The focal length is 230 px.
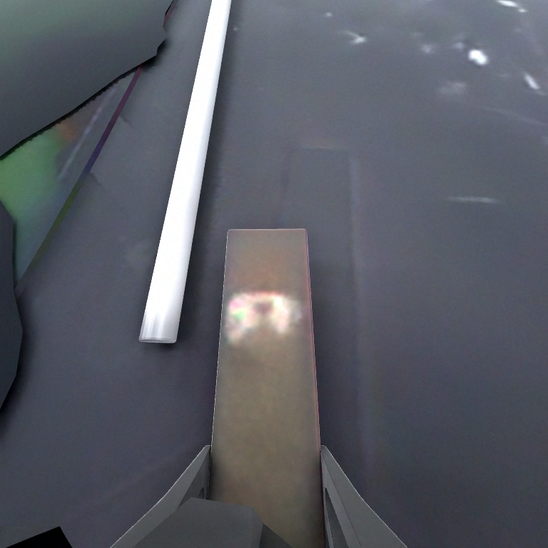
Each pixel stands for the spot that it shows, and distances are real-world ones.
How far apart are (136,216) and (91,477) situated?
0.598 feet

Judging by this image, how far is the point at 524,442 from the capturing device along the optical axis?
0.449ft

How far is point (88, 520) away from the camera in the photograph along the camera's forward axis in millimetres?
127

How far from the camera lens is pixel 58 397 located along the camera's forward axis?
0.149 metres

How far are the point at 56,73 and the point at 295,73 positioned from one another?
273 mm

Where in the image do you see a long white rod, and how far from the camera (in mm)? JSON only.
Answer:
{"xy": [178, 237], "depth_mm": 165}

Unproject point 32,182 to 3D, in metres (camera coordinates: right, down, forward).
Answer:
(-0.221, -0.084, 0.207)

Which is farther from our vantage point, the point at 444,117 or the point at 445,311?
the point at 444,117

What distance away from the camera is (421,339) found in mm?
158

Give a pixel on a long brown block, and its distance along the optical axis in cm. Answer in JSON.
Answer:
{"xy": [265, 308], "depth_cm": 12.8}

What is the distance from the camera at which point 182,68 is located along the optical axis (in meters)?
0.269

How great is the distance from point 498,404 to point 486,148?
22.6 centimetres

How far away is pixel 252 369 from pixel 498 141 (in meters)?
0.309

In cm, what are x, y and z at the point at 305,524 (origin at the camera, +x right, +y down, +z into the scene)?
(1.3, 10.6, 9.6)

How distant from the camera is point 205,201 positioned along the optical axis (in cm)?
20.2

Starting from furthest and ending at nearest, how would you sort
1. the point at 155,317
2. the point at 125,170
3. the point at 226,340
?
the point at 125,170
the point at 155,317
the point at 226,340

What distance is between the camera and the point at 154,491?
131mm

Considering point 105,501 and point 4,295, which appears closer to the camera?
point 105,501

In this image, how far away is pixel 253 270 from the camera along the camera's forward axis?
0.136m
